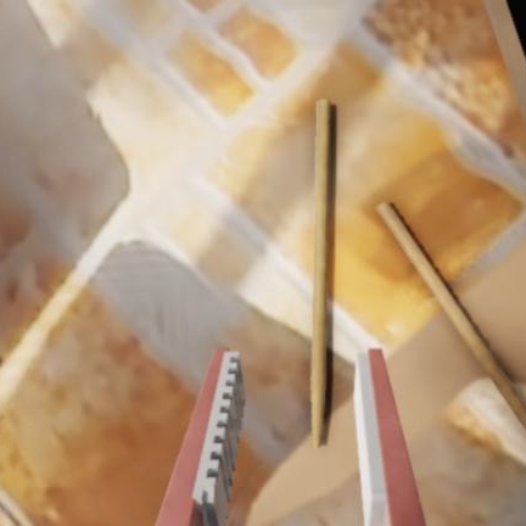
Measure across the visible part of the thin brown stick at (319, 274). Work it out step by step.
True span ≈ 16.8 cm
Opposite edges: (317, 447), (323, 99)
Span in the image = √((323 − 317)² + (447 − 99)²) = 348 px
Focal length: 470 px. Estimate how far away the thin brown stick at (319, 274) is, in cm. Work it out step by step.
Depth = focal length × true span ÷ span in the image = 470 × 16.8 ÷ 348 = 22.7 cm
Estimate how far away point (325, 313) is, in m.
0.22
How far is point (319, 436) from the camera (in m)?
0.22
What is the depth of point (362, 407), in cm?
11.2
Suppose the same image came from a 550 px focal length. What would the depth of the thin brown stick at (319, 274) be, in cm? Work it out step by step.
Depth = focal length × true span ÷ span in the image = 550 × 16.8 ÷ 348 = 26.6 cm
